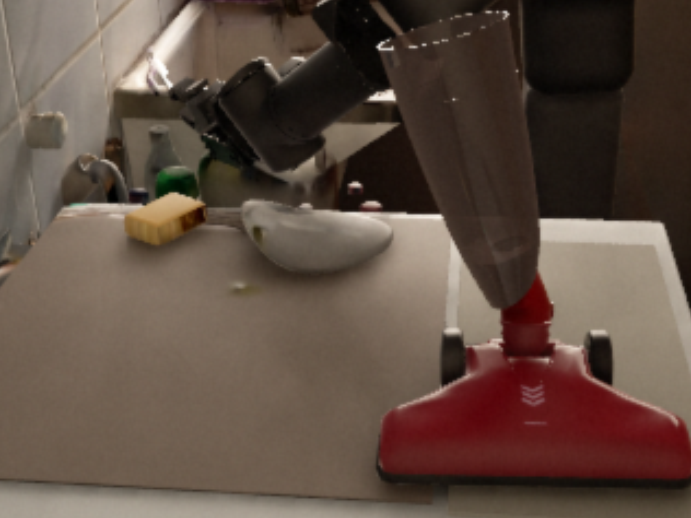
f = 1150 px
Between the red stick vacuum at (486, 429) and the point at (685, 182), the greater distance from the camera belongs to the point at (685, 182).
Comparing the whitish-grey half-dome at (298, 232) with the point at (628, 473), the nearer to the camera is the point at (628, 473).
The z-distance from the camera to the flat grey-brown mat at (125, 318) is 107.7 centimeters.
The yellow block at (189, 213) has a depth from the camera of 122.6 centimeters.
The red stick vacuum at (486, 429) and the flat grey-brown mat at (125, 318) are 39.4 centimeters apart.
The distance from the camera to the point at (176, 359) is 101.1 centimeters.
